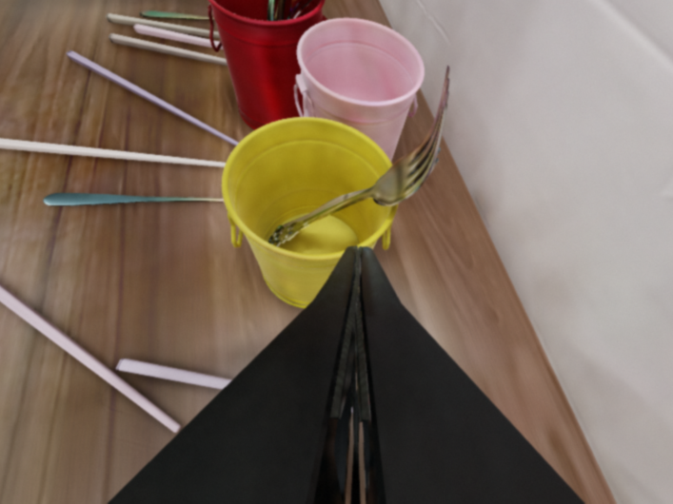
Distance of the pink utensil holder at (x=381, y=74) from the gripper fingertips, in centimeters?

22

In the left-right direction, how far is the pink chopstick at (x=165, y=419) from the fingers, in centimeters?

13 left

how far till the fingertips are even with the purple chopstick at (x=138, y=91)
I need it in centimeters.

25

What about the point at (x=78, y=418), within 60 centimeters of the jaw tips? Return a boolean.

True

Checking: how far is the pink chopstick at (x=165, y=419) from my camera right now, in centimeters?

19

